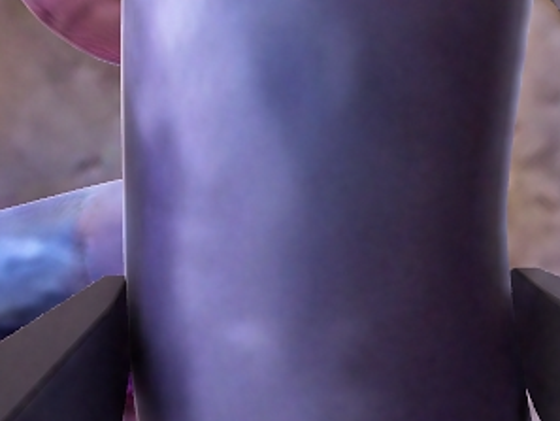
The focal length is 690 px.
<question>Could you estimate how far the spot at (434, 257) is from the camera, in inches? Leave out the unit.</question>
<answer>3.3</answer>
<question>6 in: is the spot at (121, 338) farther than that from the camera? Answer yes or no.</question>
<answer>No.</answer>
<question>Now find how far the spot at (121, 338) is from the spot at (461, 50). Report lengths in inches. Leave out the unit.</question>
<answer>2.4</answer>
<question>Can you tell how far the spot at (461, 50) is from the camera, in inches? Leave out the unit.</question>
<answer>3.1</answer>
<question>Straight-line distance, the spot at (281, 199) to the spot at (366, 167), in inches? Leave out the unit.</question>
<answer>0.4</answer>
<question>Depth estimate for the spot at (366, 167), please. Report lengths in inches. Leave out the unit.</question>
<answer>3.2</answer>
<question>Can you measure the spot at (293, 386) to the spot at (434, 257), in inches? Leave out the unit.</question>
<answer>0.9</answer>
